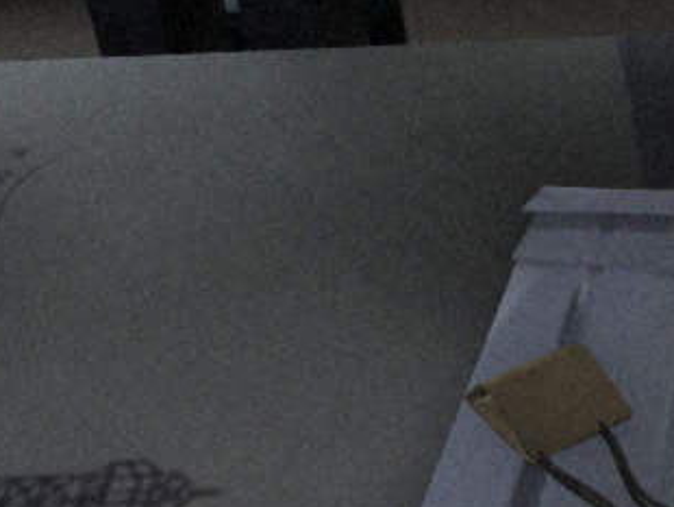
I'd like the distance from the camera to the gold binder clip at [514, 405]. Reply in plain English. By my estimate, the gold binder clip at [514, 405] is 8.2 inches from the camera.
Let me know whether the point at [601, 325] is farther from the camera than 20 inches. No
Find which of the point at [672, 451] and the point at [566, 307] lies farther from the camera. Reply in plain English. Between the point at [672, 451] and the point at [566, 307], the object deeper in the scene is the point at [566, 307].
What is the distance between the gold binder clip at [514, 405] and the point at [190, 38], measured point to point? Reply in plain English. The actual distance between the gold binder clip at [514, 405] and the point at [190, 38] is close to 17.2 inches.
